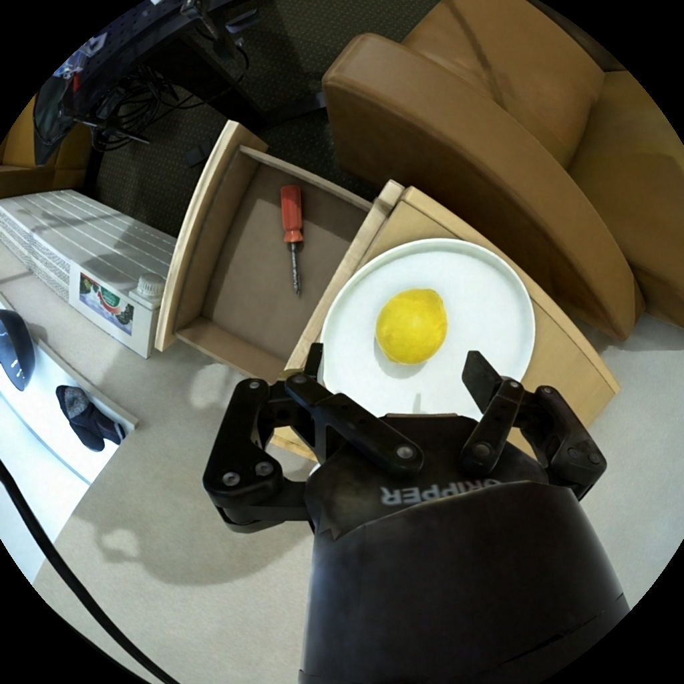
What's the distance to the red handled screwdriver at (290, 194) from the camera position?
(a) 37.0 centimetres (b) 21.8 centimetres
a
Compare the depth of the point at (125, 260) and the dark sock at (73, 402); which is closer to the camera?
(a) the dark sock at (73, 402) (b) the point at (125, 260)
a
How far away does the point at (316, 362) sit from the point where this was shot?
(a) 8.5 centimetres (b) 5.5 centimetres (c) 13.1 centimetres
c
Say whether the point at (626, 370) is located less than 20 centimetres from the camera that shot this.
(a) Yes (b) No
b
how far away is the red handled screwdriver at (290, 194) from the yellow lemon at (421, 327)
(a) 59.9 centimetres (b) 120.7 centimetres (c) 14.8 centimetres (d) 29.7 centimetres
d
how far apart the point at (125, 260) and the dark sock at (73, 402)
(a) 20.2 centimetres (b) 74.0 centimetres (c) 38.7 centimetres (d) 10.6 centimetres
c
How far away does the yellow lemon at (421, 327) sit from the point where this was shot?
(a) 14.4 centimetres (b) 22.3 centimetres
b
What's the distance to the point at (93, 386) from the camera position?
(a) 78.2 centimetres (b) 35.7 centimetres (c) 16.3 centimetres
b
